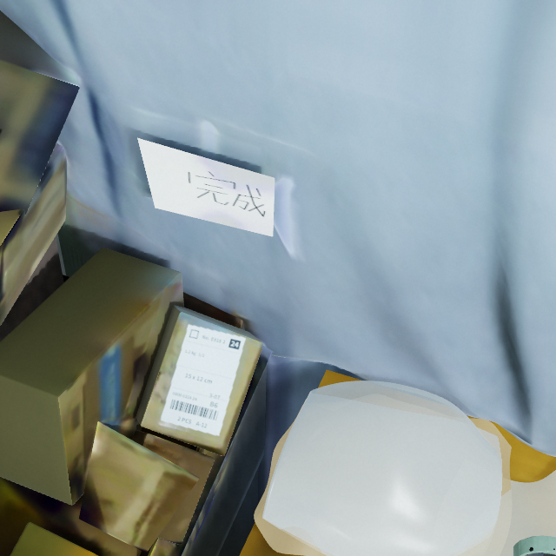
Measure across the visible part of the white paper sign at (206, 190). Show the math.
Actual size ≈ 15.1 cm
Edges: (146, 172), (273, 210)
Size in pixels = √((273 − 146)² + (210 − 172)²) = 133 px
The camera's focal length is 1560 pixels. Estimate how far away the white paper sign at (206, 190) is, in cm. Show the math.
Distance = focal length × actual size / size in pixels = 1560 × 15.1 / 133 = 177.1 cm
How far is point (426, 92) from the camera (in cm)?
143.8
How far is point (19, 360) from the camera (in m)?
1.774
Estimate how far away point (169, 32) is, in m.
1.525
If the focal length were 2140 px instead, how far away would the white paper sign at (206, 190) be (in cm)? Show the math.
Distance = focal length × actual size / size in pixels = 2140 × 15.1 / 133 = 243.0 cm
